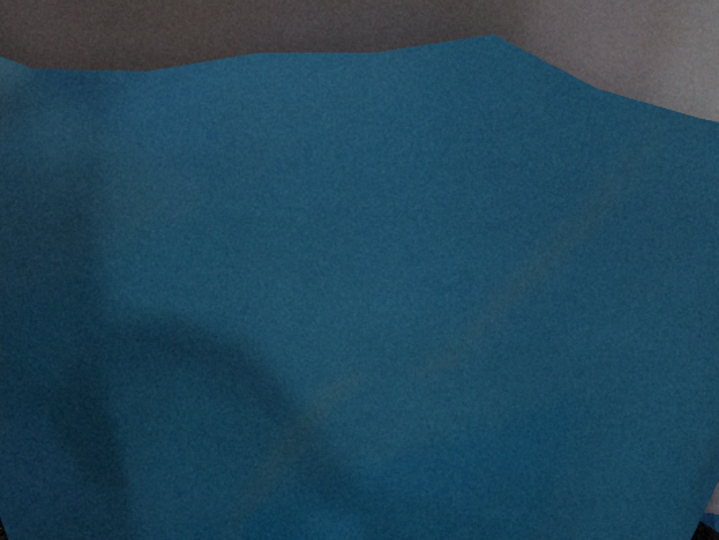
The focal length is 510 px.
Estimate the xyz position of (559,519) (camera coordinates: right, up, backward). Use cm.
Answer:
(1.7, -2.2, -4.4)

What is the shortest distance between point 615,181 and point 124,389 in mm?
38

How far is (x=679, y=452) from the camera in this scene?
0.131ft

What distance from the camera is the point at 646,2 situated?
29mm

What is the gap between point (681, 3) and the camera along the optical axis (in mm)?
29

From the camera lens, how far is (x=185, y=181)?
3.2 centimetres

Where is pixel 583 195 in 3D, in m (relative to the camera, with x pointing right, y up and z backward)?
(0.014, 0.005, -0.032)

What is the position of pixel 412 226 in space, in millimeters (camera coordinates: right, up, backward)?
(3, 3, -33)

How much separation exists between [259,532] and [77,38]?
41 millimetres

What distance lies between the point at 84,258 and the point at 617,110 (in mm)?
35

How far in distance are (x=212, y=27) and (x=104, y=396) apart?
2.8 cm

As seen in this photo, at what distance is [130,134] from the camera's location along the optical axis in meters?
0.03

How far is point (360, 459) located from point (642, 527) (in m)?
0.03

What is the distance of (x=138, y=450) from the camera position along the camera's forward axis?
0.04m

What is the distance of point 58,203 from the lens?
0.03 m

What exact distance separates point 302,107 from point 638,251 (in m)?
0.02

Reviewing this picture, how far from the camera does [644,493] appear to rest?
1.65 inches

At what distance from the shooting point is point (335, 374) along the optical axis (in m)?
0.04
